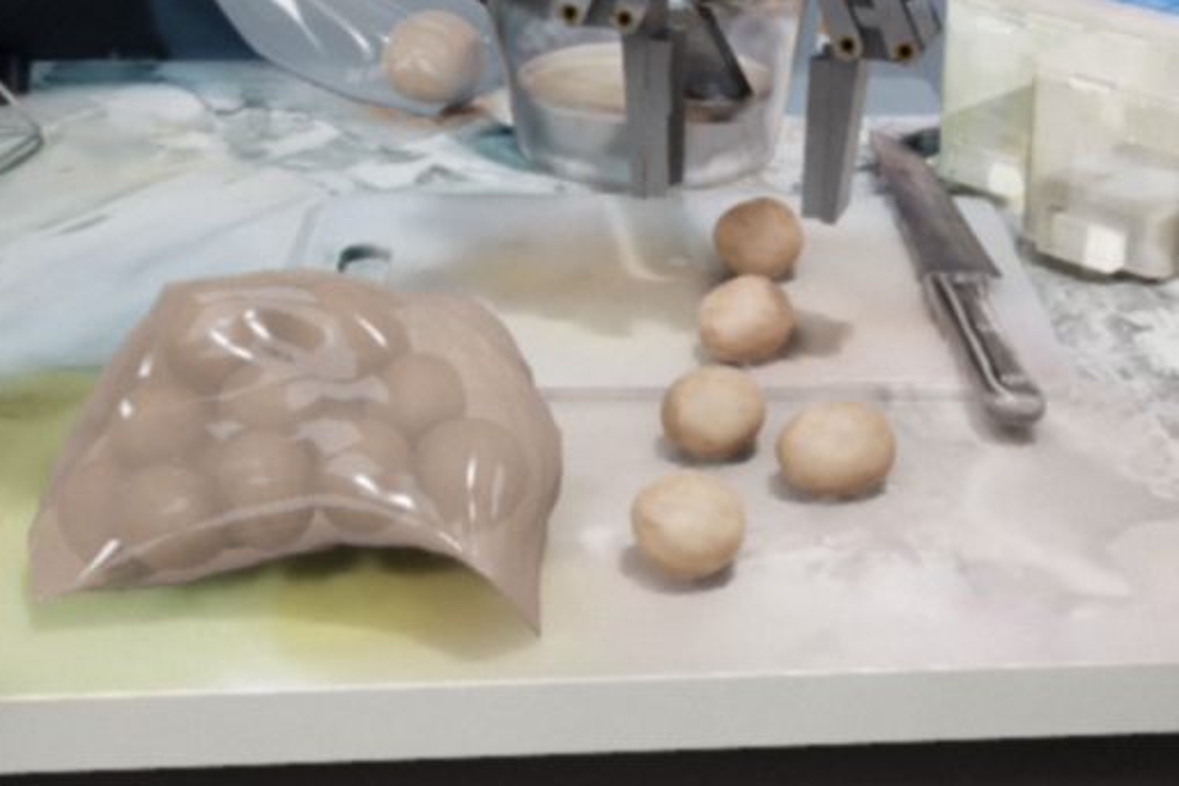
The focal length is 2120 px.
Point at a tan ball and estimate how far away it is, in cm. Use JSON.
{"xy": [711, 518], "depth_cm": 62.5}
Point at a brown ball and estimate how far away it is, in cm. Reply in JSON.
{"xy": [736, 316], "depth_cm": 75.2}
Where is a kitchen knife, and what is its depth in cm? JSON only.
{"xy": [991, 366], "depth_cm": 74.0}
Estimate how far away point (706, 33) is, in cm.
85.0
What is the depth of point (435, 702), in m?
0.59
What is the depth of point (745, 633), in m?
0.62
